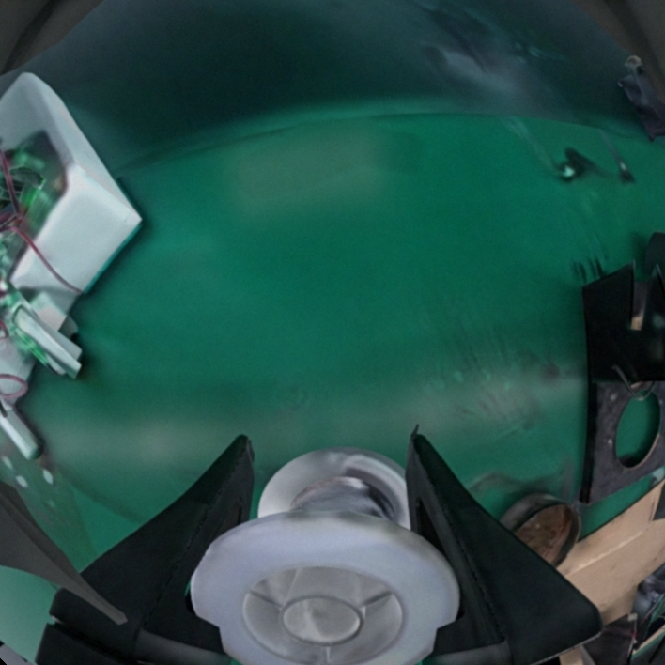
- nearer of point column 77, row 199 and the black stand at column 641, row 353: The black stand at column 641, row 353
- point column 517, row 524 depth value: 152 millimetres
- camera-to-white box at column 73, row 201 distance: 146 millimetres
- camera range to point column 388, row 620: 63 millimetres
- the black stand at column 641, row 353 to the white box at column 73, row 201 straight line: 343 millimetres
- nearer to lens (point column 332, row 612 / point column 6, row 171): Point column 332, row 612
